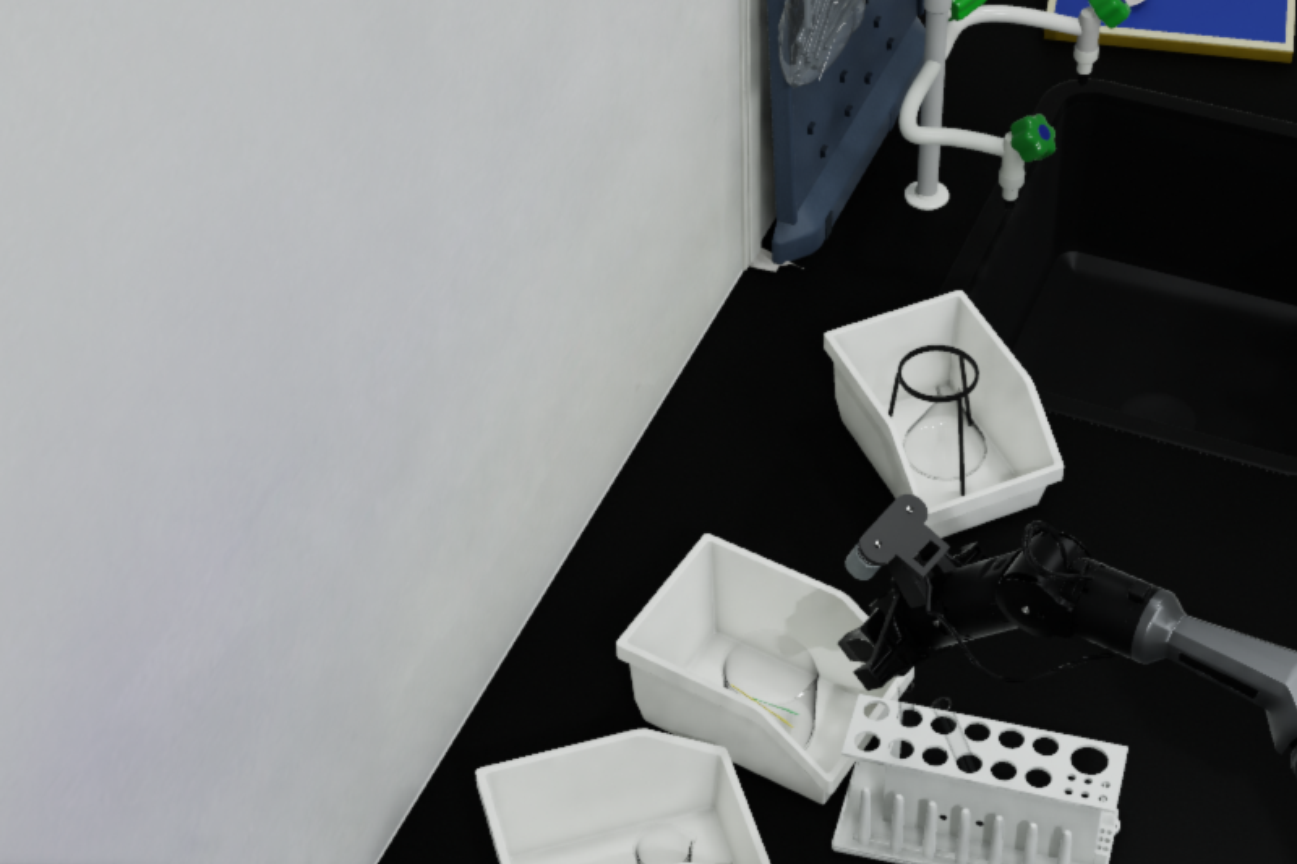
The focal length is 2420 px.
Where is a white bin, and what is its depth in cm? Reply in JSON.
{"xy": [569, 861], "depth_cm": 211.7}
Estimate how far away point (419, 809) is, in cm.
216.3
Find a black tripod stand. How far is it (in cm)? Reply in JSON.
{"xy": [942, 347], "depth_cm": 239.8}
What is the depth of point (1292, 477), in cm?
243.3
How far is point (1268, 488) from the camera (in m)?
2.423
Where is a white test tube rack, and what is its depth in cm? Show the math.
Position in the image: (934, 809)
Opposite edges: (853, 773), (1120, 827)
Size in the image = sqrt((1120 - 853)**2 + (827 - 773)**2) = 272 px
Actual size ~ 24.0 cm
Depth = focal length * actual size / size in the image = 2420 * 24.0 / 272 = 213.5 cm
